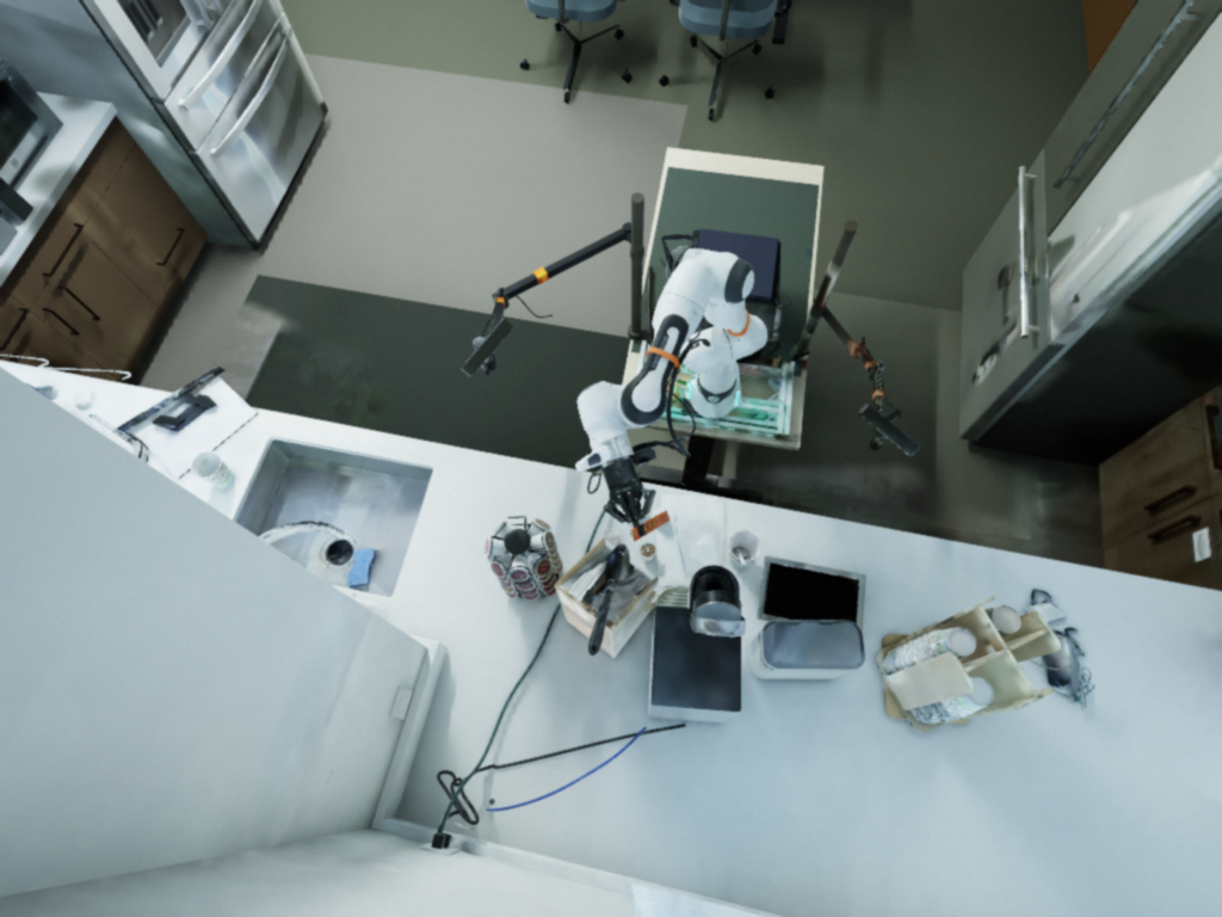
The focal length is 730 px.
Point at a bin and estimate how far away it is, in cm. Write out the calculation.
Pixel: (831, 641)
Endpoints: (749, 649), (865, 649)
Size in pixels = 865 - 749 = 116 px
Physical size ≈ 30.3 cm
Distance = focal length * physical size / size in pixels = 730 * 30.3 / 116 = 190.7 cm
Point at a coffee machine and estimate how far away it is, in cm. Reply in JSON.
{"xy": [695, 616], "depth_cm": 162.3}
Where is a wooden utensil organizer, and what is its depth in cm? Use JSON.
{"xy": [629, 621], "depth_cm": 176.9}
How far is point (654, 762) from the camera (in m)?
1.88
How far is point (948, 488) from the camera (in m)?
3.09
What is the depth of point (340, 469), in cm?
241.4
